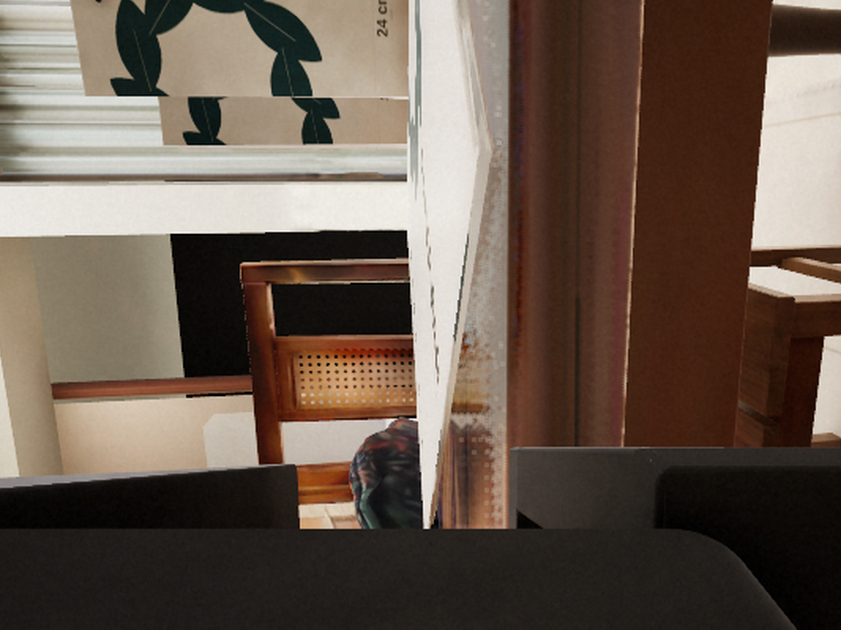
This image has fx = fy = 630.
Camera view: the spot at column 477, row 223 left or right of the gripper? Right
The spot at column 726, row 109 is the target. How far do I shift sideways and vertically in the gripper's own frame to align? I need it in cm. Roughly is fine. Right by 13cm, then up by 9cm
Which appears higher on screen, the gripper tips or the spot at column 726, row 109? The spot at column 726, row 109
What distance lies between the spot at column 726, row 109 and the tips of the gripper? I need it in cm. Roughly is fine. About 23cm
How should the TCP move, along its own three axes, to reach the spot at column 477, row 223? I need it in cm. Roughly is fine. Right by 1cm, then up by 5cm, then forward by 2cm
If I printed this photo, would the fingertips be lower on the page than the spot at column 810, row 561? No
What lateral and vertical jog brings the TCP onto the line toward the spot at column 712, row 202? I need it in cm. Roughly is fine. Right by 12cm, then up by 5cm
